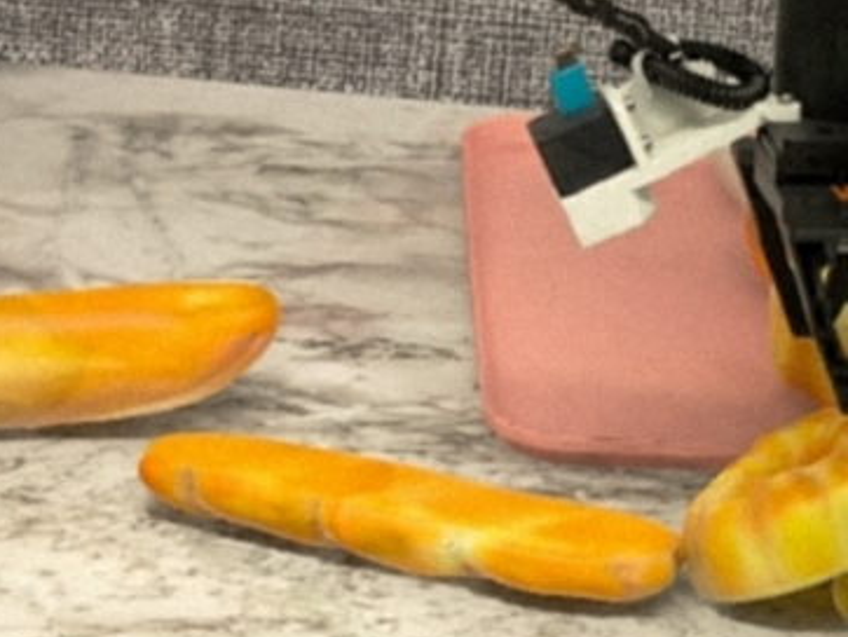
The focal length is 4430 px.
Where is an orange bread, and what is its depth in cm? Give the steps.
Position in the image: (572, 549)
Edges: (140, 459), (674, 576)
Size in the image = √((674 - 140)² + (576 - 459)²) = 547 px
Physical size ≈ 20.7 cm
Depth = focal length · physical size / size in the image = 4430 · 20.7 / 547 = 167.6 cm
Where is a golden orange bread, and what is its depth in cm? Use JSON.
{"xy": [64, 333], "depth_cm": 172.3}
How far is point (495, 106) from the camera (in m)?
2.179
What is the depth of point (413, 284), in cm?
192.1
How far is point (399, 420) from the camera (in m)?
1.784
